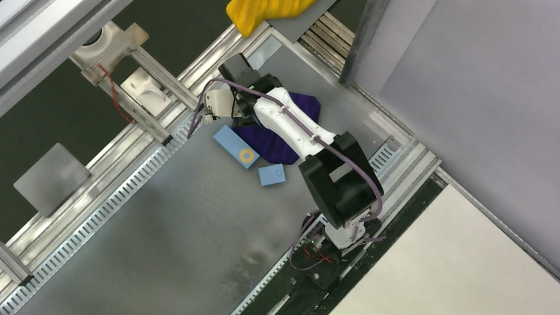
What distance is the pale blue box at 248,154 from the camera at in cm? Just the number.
118.1
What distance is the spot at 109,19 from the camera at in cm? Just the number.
28.3
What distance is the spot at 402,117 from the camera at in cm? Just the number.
120.2
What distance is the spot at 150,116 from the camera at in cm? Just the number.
118.5
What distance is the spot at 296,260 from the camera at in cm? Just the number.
114.5
